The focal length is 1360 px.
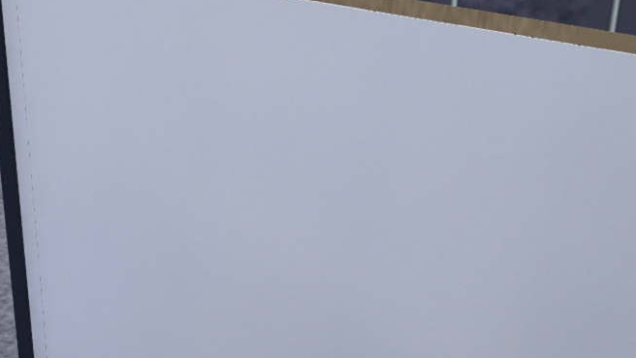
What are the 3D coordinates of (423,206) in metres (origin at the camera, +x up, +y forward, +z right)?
(-0.018, 0.907, 0.070)

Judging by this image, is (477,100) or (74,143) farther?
(74,143)

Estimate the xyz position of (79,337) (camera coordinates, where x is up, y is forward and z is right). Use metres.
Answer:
(-0.125, 1.071, -0.189)

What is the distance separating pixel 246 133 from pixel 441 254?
6.14 inches

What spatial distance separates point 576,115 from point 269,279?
0.871 ft

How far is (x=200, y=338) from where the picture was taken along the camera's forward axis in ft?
3.38

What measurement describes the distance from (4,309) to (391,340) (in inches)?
20.94

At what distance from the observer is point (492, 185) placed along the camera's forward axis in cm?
88.2

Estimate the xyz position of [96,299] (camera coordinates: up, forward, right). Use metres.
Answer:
(-0.093, 1.045, -0.171)

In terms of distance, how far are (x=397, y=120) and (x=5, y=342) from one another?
0.59 meters

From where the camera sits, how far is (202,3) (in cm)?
88.7

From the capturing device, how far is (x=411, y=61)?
0.86m

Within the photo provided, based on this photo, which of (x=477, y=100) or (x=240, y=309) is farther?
(x=240, y=309)

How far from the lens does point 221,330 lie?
1.02 metres

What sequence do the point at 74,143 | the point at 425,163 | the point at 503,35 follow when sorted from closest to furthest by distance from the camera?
the point at 503,35 → the point at 425,163 → the point at 74,143

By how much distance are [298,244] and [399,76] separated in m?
0.16

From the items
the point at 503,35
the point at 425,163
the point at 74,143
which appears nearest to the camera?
the point at 503,35

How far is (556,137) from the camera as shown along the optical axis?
0.85 meters

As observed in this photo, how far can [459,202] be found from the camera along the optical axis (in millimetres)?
896

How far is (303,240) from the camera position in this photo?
0.95 m

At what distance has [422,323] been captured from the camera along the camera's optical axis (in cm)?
95.4

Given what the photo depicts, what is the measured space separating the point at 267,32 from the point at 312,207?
0.13 m

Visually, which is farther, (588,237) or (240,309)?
(240,309)
